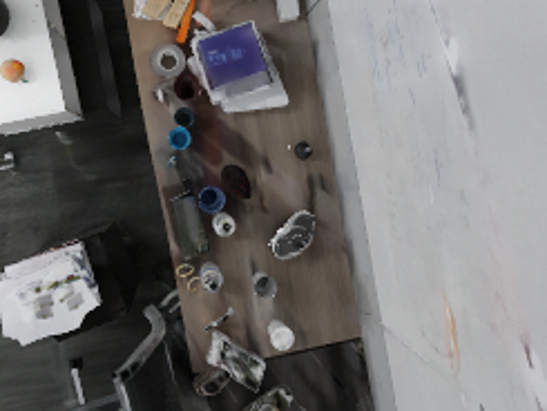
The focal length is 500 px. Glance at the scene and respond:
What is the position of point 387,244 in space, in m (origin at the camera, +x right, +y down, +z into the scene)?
(0.324, 0.105, 1.524)

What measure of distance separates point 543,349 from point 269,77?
1.082 meters

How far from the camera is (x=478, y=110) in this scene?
953 millimetres

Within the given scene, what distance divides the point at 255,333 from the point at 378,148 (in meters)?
0.812

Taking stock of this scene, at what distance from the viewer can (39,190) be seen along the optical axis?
2.351 meters

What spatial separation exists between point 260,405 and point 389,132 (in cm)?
100.7

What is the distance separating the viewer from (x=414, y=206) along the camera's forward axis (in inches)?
51.18

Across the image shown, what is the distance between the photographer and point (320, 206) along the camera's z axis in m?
1.835

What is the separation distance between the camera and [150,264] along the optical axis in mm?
2491

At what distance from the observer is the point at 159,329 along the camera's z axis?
172.4 cm

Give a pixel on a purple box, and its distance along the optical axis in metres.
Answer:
(222, 50), 1.471 metres

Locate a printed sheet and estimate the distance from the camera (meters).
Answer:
(39, 293), 1.744 meters

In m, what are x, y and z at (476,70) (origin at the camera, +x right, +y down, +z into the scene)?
(0.367, -0.253, 0.931)

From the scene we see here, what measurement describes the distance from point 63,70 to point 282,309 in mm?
1214

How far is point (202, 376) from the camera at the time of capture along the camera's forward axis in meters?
1.735

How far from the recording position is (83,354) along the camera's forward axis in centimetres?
246.5
